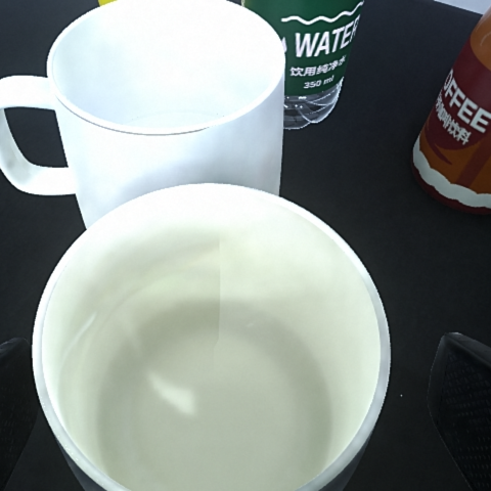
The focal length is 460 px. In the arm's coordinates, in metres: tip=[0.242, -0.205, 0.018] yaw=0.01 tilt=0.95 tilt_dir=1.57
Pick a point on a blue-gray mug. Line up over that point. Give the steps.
Blue-gray mug: at (220, 342)
Where the gripper would land: (226, 427)
Error right in the picture ≈ -0.002 m
Error up in the picture ≈ 0.033 m
Picture right, in the arm's axes = (cos(yaw), sin(yaw)) = (cos(0.01), sin(0.01)) = (1.000, 0.010)
Picture up, in the arm's axes = (-sin(yaw), cos(yaw)) = (-0.010, 1.000)
Move = error right × picture right + error up × picture up = -0.002 × (1.000, 0.010) + 0.033 × (-0.010, 1.000) = (-0.002, 0.033) m
Target = tip + move = (0.242, -0.205) + (-0.002, 0.033) = (0.240, -0.172) m
Distance to move = √((-0.002)² + 0.033²) = 0.033 m
Lined up before moving (within 0.02 m)? 0.033 ≥ 0.02, so no
